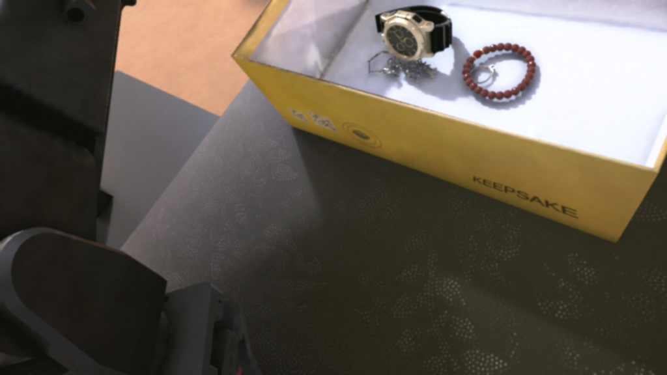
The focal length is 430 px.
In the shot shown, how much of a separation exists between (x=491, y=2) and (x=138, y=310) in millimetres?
416

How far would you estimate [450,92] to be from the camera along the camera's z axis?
399 mm

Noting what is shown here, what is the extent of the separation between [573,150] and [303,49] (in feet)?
0.945

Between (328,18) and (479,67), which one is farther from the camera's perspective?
(328,18)

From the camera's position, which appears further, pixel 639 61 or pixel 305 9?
pixel 305 9

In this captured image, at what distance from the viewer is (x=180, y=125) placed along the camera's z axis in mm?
828

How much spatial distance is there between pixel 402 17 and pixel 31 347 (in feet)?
1.162

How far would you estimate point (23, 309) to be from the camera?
0.151 metres

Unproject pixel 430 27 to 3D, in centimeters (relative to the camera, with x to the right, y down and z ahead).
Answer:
(8.5, -14.1, 37.7)

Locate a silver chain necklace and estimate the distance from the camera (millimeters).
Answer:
[421, 64], 417 millimeters

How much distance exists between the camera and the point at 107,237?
0.765 metres

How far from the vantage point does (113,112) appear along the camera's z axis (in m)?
0.929

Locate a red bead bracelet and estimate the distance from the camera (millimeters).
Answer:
[466, 75], 387 millimeters

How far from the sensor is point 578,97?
0.353m

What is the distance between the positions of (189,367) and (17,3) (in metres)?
0.187

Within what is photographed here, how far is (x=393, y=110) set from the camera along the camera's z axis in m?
0.294

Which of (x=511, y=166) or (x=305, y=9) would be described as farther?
(x=305, y=9)

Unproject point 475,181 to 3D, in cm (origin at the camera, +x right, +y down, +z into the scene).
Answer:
(11.2, -0.4, 33.5)

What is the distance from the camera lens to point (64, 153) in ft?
0.662
